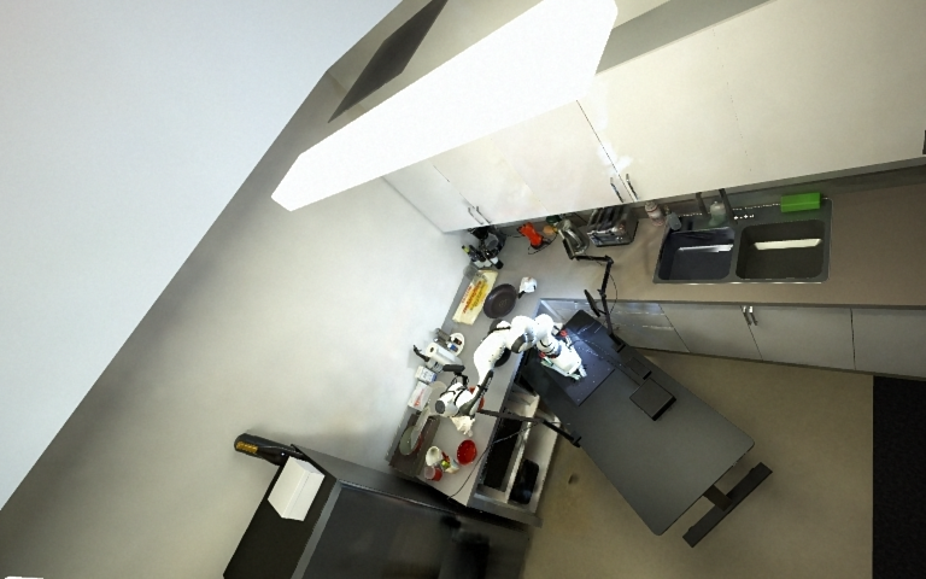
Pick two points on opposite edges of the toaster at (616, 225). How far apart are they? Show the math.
Actual span ≈ 35.1 cm
Edges: (586, 230), (638, 222)
Span in pixels = √((638 − 586)² + (230 − 222)²) = 53 px
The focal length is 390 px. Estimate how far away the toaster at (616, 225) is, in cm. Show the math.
Distance from the camera = focal length × actual span / span in pixels = 390 × 35.1 / 53 = 258.3 cm
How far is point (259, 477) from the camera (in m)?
2.341
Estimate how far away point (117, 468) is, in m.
1.900
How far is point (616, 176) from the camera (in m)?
2.044
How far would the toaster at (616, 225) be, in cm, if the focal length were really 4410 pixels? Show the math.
Distance from the camera = focal length × actual span / span in pixels = 4410 × 35.1 / 53 = 2920.6 cm
